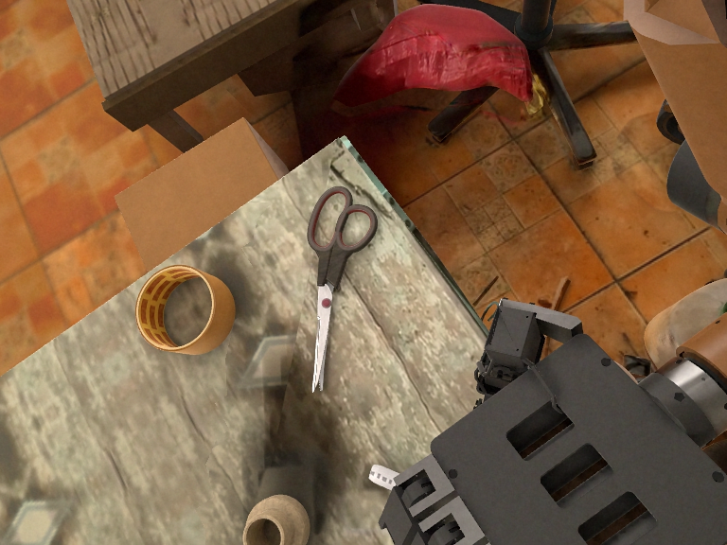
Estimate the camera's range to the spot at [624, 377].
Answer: 32.9 centimeters
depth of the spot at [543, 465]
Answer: 32.2 centimeters
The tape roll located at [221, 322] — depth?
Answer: 55.4 centimeters
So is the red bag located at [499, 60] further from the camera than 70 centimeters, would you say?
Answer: yep
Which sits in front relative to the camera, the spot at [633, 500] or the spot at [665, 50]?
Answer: the spot at [665, 50]
